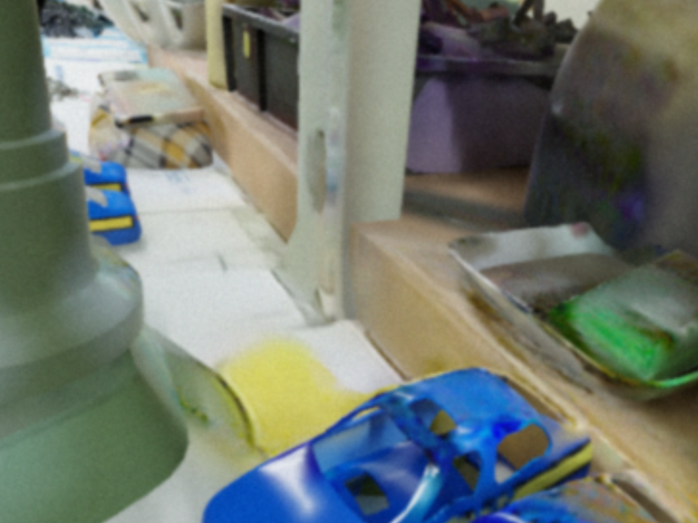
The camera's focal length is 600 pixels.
Guess how far pixel column 236, row 495 is from the lens. Reply in plain English.
The scene depth at pixel column 236, row 495 is 17.3 centimeters.
Find the depth of pixel column 434, row 188. Reply in plain English.
The distance between the lens and pixel column 434, row 188 is 41.7 centimeters.
Depth of pixel column 399, row 152 from the viewer? Reply in plain English.
Along the camera's viewing axis, pixel column 399, row 152 is 34.1 centimeters out.
Straight-line distance, pixel column 399, row 152 to pixel column 509, row 368? Reply in plain English.
Measured in 3D, the distance from pixel column 399, row 152 to pixel column 509, row 368 is 15.5 centimeters.
